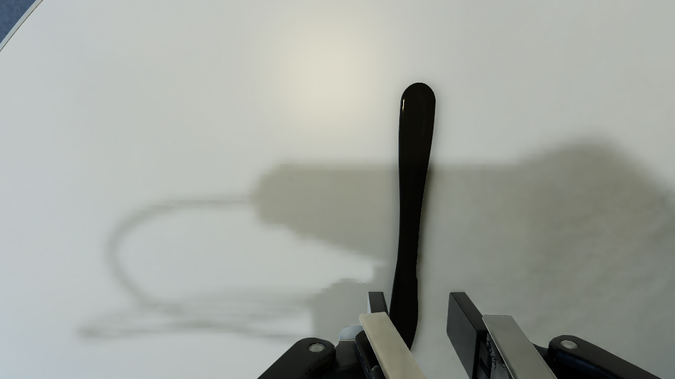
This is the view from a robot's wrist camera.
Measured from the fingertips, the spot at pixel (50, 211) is two hundred nineteen millimetres away.
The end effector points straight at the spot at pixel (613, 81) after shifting one hundred eighteen millimetres to the right and one hundred six millimetres up.
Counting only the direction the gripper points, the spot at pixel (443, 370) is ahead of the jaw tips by sixty-six millimetres.
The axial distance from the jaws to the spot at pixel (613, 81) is sixty-three millimetres.
